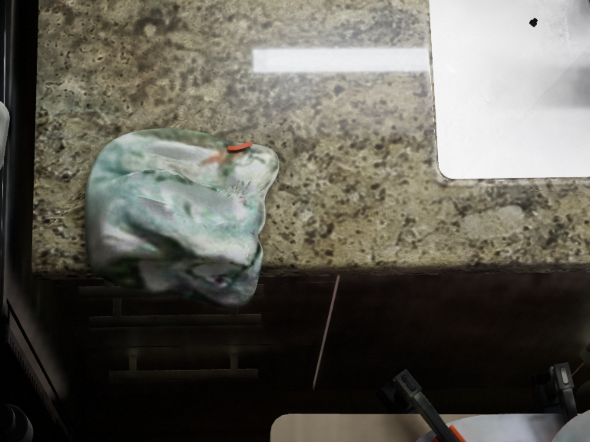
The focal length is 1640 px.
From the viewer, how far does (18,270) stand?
5.471 feet

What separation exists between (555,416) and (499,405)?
0.81 metres

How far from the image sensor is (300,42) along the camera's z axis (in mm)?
1671

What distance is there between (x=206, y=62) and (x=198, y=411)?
886 millimetres

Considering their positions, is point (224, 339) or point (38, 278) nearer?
point (38, 278)

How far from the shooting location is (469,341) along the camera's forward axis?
205.6 cm

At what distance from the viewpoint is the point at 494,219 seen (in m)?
1.62

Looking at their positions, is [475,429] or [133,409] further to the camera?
[133,409]

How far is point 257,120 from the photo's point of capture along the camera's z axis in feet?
5.39

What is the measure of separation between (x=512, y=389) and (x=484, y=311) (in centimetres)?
57.3

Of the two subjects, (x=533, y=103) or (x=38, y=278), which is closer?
(x=38, y=278)

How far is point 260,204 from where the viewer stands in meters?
1.61

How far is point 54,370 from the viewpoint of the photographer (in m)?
2.00

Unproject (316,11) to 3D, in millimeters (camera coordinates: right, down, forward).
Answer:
(22, -214, 1682)

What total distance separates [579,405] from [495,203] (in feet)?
2.96

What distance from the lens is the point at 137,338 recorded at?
1996 millimetres

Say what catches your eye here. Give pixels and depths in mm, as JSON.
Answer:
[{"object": "dish cloth", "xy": [196, 245], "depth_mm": 1572}]

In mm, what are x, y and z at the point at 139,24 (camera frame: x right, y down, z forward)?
(-158, -199, 1671)
